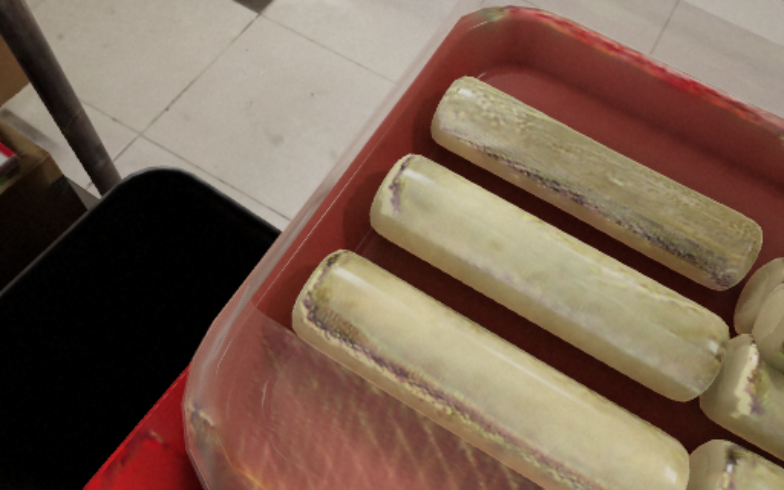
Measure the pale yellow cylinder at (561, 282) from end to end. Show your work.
True size ≈ 18.2 cm
Edge pixels: (382, 182), (719, 372)
Size in pixels = √((719 - 382)² + (372 - 182)²) = 387 px
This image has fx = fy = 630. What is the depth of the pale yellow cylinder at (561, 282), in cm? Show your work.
Distance from the camera = focal length × true size / size in pixels = 630 × 18.2 / 387 = 29.6 cm
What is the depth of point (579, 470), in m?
0.264
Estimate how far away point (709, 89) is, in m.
0.385
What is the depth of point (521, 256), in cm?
30.6
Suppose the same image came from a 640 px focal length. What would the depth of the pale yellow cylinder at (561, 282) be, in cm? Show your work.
Distance from the camera = focal length × true size / size in pixels = 640 × 18.2 / 387 = 30.1 cm
